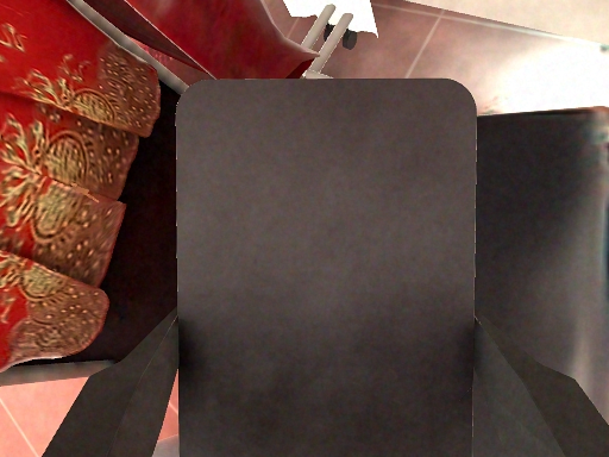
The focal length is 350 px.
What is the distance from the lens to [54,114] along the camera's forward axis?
10.34 inches

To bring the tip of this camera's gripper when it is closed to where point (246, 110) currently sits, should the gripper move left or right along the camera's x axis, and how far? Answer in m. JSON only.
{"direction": "left", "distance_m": 0.023}

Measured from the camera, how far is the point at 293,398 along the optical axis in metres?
0.101

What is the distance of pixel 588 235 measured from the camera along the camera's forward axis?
30.6 cm

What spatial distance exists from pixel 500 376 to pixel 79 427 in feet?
0.314

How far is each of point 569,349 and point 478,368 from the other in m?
0.268

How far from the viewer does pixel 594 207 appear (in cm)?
30.9

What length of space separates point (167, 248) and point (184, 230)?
0.309 metres

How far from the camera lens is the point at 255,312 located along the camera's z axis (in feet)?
0.331

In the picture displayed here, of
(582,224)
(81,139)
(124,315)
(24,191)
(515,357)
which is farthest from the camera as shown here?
(124,315)

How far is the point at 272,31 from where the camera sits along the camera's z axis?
1.525 ft

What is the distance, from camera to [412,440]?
0.101m

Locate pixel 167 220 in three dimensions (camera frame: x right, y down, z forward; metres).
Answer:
(-0.151, -0.009, 0.382)

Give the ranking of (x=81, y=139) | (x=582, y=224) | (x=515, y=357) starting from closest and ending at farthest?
(x=515, y=357), (x=81, y=139), (x=582, y=224)

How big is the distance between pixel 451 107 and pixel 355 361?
0.078m

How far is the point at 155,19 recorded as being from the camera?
1.034ft

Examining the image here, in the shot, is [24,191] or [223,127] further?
[24,191]

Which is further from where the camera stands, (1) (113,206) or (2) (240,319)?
(1) (113,206)

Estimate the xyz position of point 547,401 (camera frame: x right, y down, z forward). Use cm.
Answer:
(5.2, 3.7, 7.4)

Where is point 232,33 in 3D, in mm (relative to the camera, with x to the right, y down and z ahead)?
(-81, -220, 392)

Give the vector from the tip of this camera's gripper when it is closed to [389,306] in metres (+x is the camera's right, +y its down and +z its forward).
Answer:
(0.018, 0.001, -0.019)

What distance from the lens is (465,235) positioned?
0.326ft

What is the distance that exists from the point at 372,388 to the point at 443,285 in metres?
0.036

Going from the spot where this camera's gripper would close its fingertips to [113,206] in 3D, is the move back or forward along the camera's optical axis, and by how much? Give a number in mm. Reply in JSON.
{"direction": "forward", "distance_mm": 194}

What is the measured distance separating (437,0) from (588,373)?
94.9cm

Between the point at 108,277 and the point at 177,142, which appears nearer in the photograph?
the point at 177,142

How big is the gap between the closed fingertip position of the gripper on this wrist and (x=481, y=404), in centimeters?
27.5
